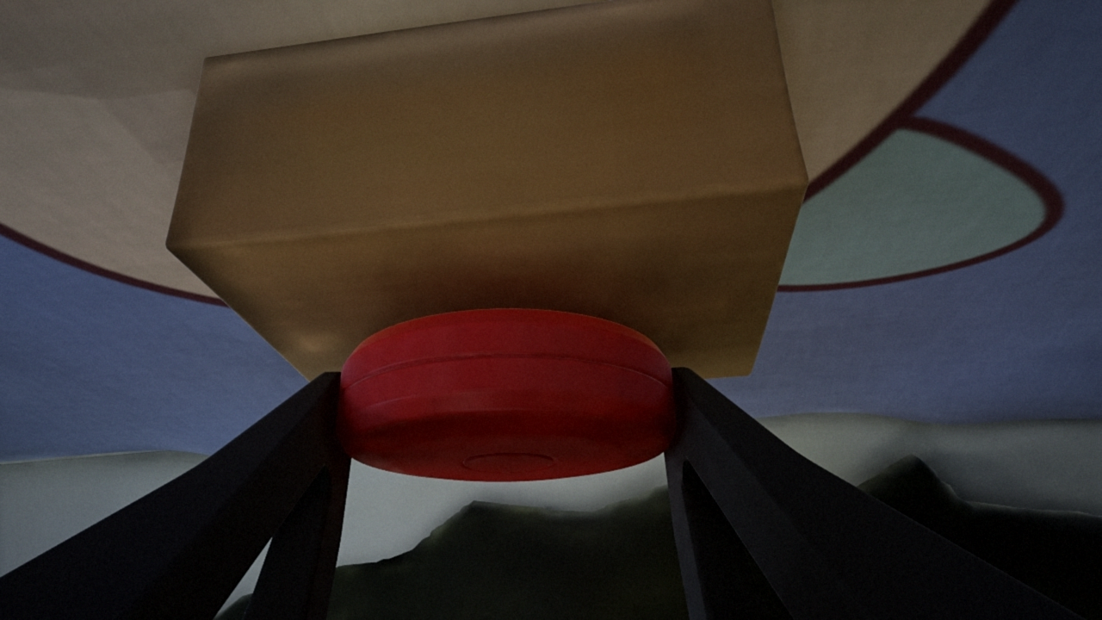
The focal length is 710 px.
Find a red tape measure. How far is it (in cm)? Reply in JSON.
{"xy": [421, 400], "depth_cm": 8.9}
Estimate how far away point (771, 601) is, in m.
0.200
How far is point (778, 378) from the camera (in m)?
0.225
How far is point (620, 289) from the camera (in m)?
0.109
